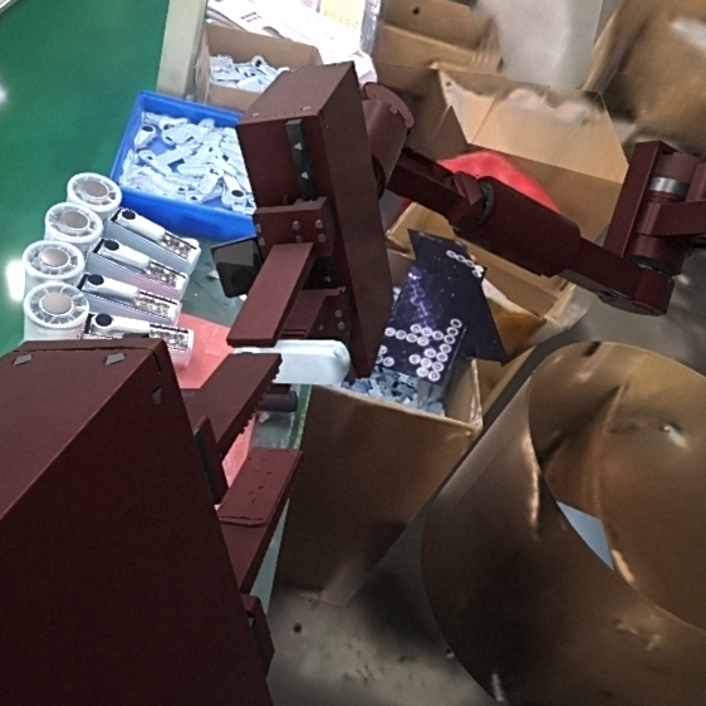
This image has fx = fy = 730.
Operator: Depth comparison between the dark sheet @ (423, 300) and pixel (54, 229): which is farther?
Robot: the dark sheet @ (423, 300)
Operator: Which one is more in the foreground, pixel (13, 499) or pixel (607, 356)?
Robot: pixel (13, 499)
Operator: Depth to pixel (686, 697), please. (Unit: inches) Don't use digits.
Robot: forty-eight inches
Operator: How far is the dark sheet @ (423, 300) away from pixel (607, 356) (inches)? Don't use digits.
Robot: twenty-one inches
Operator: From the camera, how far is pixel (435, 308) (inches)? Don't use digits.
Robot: forty-five inches
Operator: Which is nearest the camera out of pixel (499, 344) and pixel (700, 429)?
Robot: pixel (499, 344)
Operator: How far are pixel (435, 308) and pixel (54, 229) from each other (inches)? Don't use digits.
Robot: twenty-five inches
